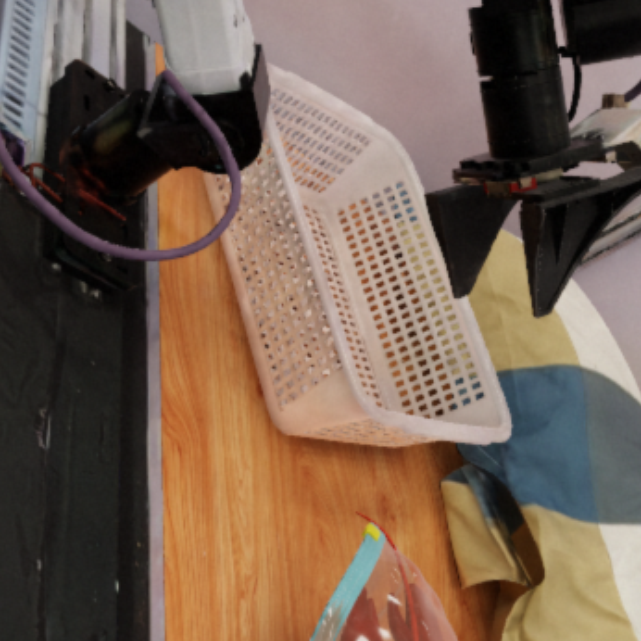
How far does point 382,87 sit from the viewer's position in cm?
118.7

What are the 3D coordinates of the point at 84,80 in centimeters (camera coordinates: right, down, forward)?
(-18.5, -18.9, 83.2)

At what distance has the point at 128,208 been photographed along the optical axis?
802 mm

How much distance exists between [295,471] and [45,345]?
0.836 feet

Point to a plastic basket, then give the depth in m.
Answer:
[321, 408], 0.834 m

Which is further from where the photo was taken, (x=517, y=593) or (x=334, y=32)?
(x=334, y=32)

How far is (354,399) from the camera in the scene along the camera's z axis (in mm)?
808

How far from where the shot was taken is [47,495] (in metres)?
0.655

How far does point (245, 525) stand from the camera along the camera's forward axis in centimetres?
79.3

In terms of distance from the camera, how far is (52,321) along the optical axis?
2.362 feet

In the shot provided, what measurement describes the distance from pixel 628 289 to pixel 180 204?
72.0 centimetres

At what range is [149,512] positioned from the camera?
739mm

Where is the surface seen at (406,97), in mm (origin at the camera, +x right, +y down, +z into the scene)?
(99, -257, 1203)

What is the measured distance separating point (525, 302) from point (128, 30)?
19.14 inches

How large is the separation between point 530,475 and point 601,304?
494 mm

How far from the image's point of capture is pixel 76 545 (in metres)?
0.657
